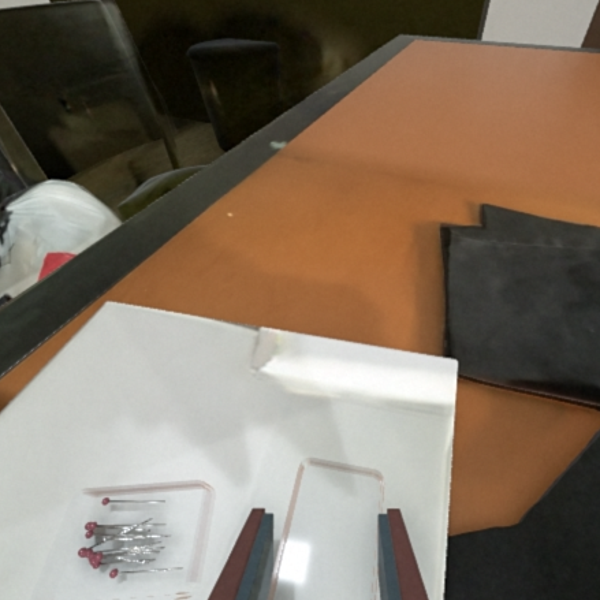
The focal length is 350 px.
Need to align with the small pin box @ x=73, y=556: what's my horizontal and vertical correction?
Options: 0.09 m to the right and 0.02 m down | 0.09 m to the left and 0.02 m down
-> 0.09 m to the left and 0.02 m down
